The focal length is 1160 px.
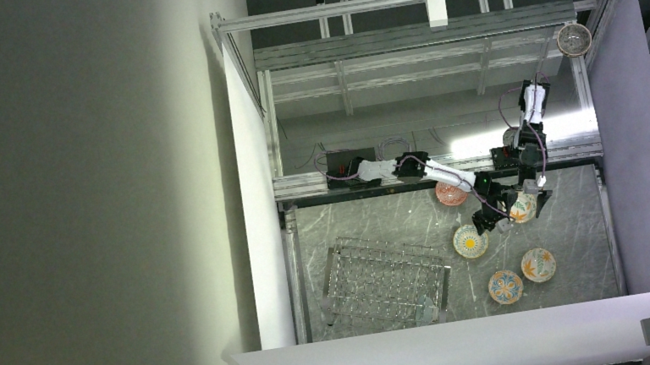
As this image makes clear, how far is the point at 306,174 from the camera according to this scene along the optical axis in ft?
13.96

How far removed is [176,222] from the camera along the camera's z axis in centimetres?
252.5

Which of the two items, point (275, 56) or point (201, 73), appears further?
point (275, 56)

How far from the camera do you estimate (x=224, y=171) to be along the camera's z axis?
3.51m

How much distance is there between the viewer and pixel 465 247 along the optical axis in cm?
413.5

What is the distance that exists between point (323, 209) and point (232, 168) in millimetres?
598

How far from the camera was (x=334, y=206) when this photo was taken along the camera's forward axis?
421.9 cm

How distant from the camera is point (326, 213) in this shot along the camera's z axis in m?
4.22

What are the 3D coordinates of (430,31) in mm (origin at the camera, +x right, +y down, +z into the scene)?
(397, -569, 4354)

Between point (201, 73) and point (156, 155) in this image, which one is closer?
point (156, 155)

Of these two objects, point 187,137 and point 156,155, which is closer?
point 156,155

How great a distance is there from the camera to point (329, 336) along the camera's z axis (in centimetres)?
410.5

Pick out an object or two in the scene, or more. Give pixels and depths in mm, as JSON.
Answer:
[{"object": "silver metal dish rack", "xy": [330, 264], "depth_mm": 3745}, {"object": "white bowl", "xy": [543, 270], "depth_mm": 4092}]

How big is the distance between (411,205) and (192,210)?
1.56 metres

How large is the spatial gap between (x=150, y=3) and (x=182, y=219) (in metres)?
0.49

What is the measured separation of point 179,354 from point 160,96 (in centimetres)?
59.7

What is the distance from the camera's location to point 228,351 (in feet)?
9.84

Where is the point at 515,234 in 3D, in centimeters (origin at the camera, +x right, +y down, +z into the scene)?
(68.4, 18.6, 414.4)
